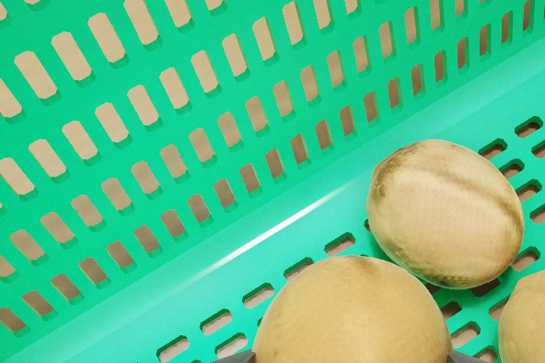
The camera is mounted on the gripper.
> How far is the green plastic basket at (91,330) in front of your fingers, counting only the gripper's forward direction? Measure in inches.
2.0 inches
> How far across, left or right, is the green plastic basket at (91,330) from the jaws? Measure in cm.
Left: 6.1 centimeters
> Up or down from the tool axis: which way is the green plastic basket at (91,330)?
Down
